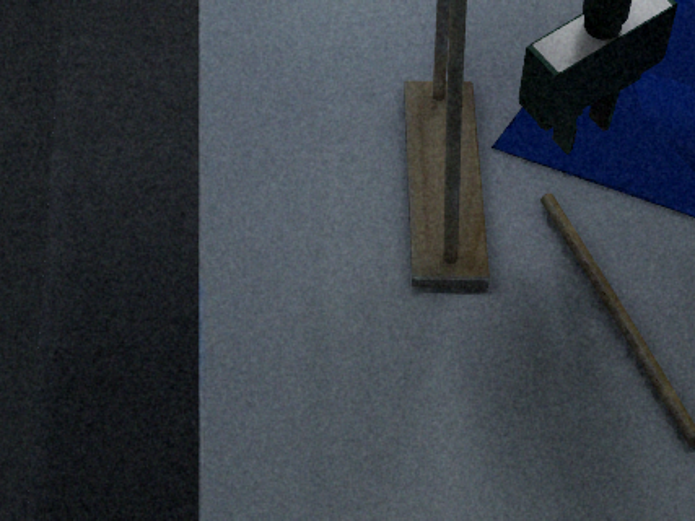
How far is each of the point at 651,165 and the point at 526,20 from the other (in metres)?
0.304

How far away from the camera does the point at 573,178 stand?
212.7 centimetres

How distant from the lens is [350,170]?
83.83 inches

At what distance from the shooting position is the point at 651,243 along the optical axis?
205.0cm

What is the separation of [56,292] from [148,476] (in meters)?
0.421

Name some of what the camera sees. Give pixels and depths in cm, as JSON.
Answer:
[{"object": "wooden rod", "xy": [694, 437], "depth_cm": 182.3}, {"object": "light wooden rack", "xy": [450, 197], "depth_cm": 194.5}]

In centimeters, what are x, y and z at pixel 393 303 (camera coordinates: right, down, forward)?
(4.7, 4.4, 197.2)

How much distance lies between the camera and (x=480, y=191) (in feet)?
6.845

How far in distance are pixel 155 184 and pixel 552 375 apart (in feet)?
4.840

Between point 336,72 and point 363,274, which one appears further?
point 336,72

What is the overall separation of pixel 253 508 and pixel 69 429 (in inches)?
44.19

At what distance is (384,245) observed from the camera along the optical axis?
6.688 ft

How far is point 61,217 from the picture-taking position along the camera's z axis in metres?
3.190

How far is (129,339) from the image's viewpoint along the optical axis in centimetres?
298.2

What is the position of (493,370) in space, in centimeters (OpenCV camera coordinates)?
(14.5, 10.9, 190.4)

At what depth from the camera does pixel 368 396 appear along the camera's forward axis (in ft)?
6.149

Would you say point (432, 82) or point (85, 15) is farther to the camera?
point (85, 15)
